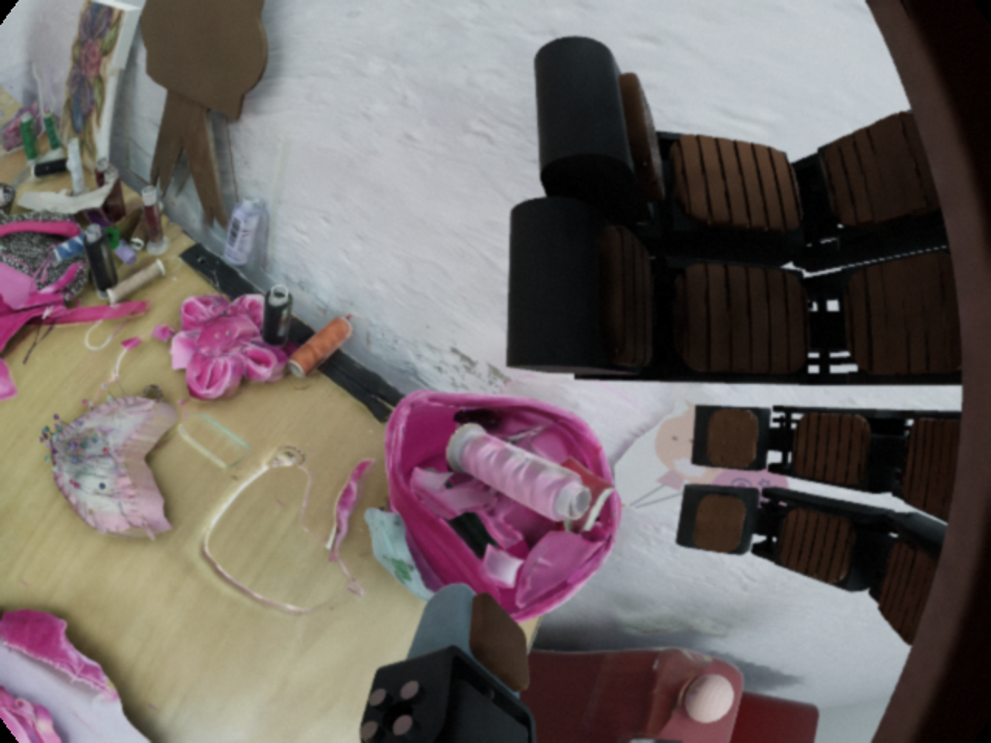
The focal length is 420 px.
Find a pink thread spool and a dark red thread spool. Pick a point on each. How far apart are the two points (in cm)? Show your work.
Pink thread spool: at (462, 451), depth ~ 16.8 cm
Dark red thread spool: at (152, 220), depth ~ 24.1 cm
Offset across the image ~ 30.6 cm
Depth offset = 24.1 - 16.8 = 7.3 cm
Total distance = sqrt(offset across the image**2 + depth offset**2) = sqrt(30.6**2 + 7.3**2) = 31.5 cm
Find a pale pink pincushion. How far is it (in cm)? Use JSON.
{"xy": [106, 451], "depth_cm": 15.9}
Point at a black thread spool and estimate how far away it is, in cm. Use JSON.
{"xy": [104, 273], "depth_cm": 20.9}
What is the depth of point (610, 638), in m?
0.72
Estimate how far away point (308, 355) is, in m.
0.28
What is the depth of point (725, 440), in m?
0.11
